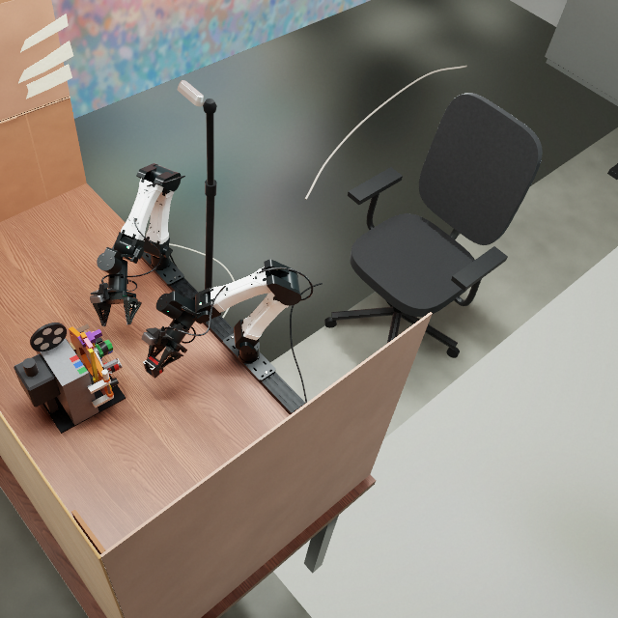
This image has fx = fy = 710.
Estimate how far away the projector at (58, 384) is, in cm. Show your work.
Real size ≈ 18.7 cm
Endpoints: (35, 406), (82, 363)
Size in the image = √((82 − 35)² + (406 − 363)²) = 64 px
Depth = focal length × real size / size in the image = 710 × 18.7 / 64 = 207.5 cm
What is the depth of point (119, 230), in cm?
264.7
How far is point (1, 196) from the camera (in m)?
2.543
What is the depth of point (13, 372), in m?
2.236
